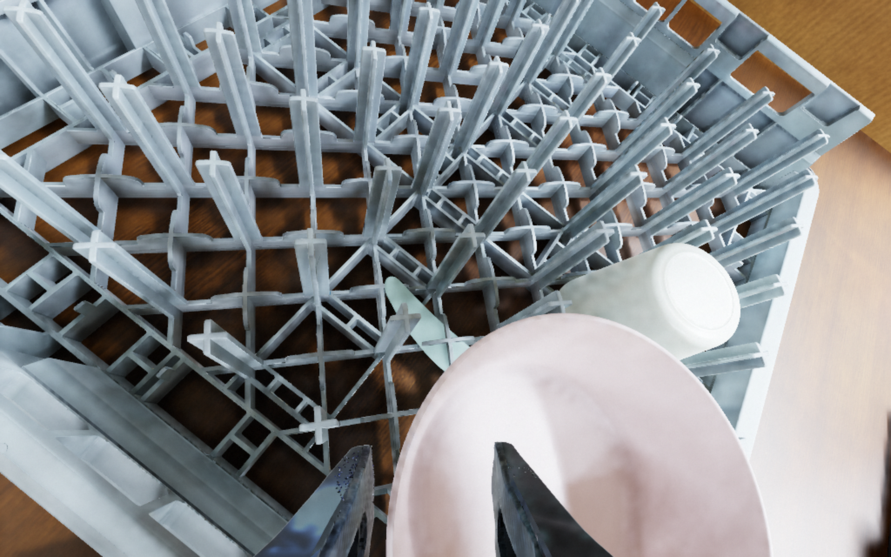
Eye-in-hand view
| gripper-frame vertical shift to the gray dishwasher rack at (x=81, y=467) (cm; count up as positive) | -2.3 |
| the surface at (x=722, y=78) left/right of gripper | right |
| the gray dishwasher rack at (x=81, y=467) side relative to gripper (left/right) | left |
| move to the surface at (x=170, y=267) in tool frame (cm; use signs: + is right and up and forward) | -14.4, +0.5, +13.8 |
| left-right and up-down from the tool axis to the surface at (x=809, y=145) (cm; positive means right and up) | +29.5, +6.6 |
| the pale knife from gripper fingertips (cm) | 15.5 |
